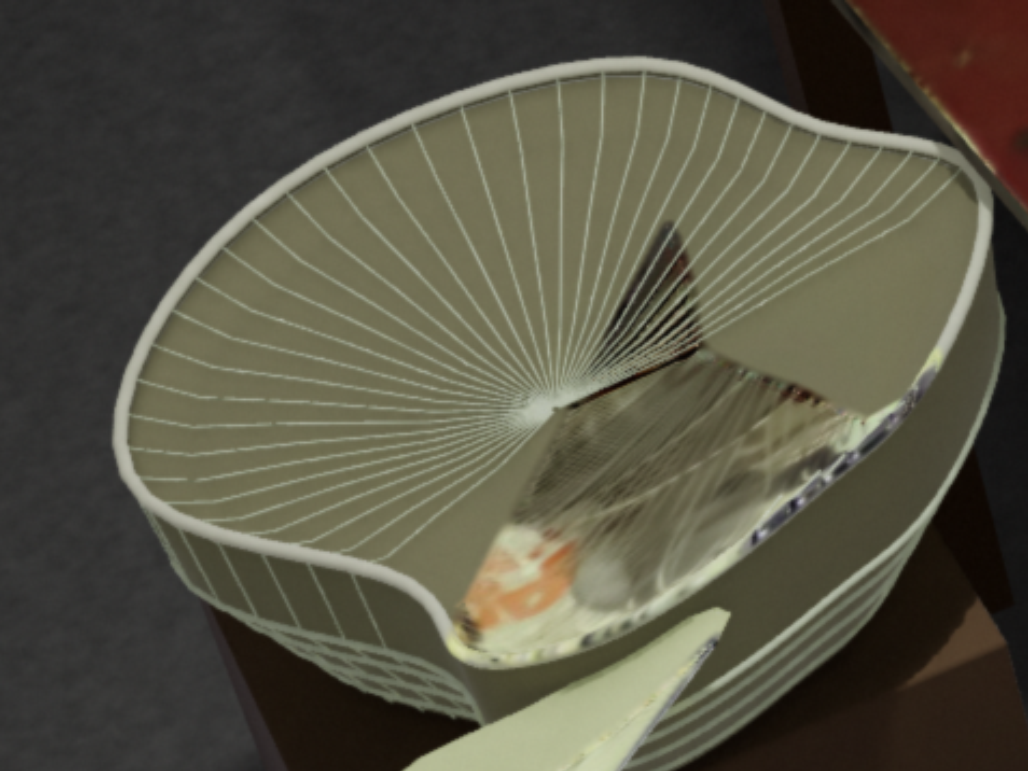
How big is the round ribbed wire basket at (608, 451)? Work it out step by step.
Actual size: about 46.1 cm
Edges: (278, 642), (905, 135)
Size in pixels = sqrt((905 - 278)^2 + (642 - 135)^2) = 806 px
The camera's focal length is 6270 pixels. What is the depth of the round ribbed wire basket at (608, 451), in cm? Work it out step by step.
Distance from the camera = focal length * actual size / size in pixels = 6270 * 46.1 / 806 = 358.6 cm
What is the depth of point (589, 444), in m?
3.538
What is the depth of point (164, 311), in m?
3.613
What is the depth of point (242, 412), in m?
3.586
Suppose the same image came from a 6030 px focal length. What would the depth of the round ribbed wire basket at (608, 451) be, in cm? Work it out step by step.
Distance from the camera = focal length * actual size / size in pixels = 6030 * 46.1 / 806 = 344.9 cm
